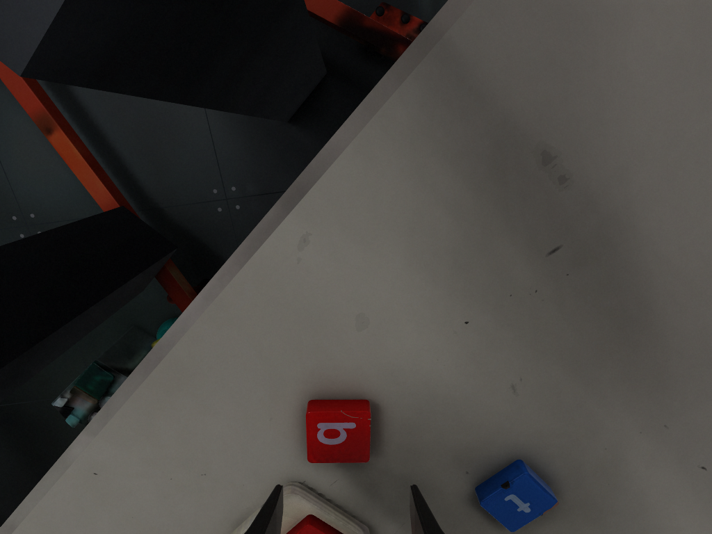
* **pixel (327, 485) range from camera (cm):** 21.2
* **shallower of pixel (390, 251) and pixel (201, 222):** pixel (390, 251)
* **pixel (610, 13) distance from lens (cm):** 14.1
